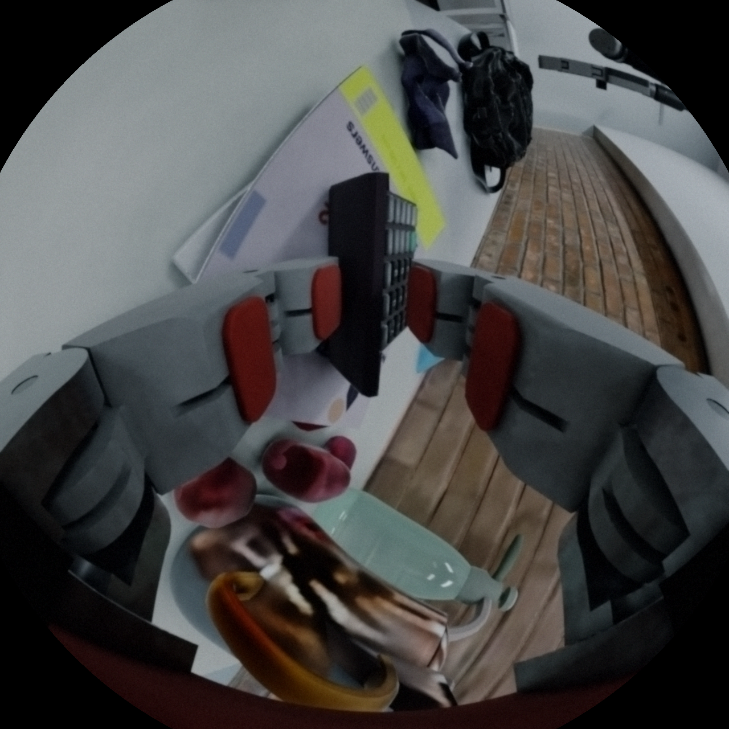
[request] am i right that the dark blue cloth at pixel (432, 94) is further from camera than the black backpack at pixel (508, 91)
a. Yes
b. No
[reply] b. No
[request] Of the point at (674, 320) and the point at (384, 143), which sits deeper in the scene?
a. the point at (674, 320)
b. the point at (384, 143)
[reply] a. the point at (674, 320)
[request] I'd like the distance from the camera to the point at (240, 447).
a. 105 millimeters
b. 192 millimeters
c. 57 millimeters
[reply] b. 192 millimeters
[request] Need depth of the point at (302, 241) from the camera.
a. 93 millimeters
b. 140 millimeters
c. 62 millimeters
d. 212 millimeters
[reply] b. 140 millimeters
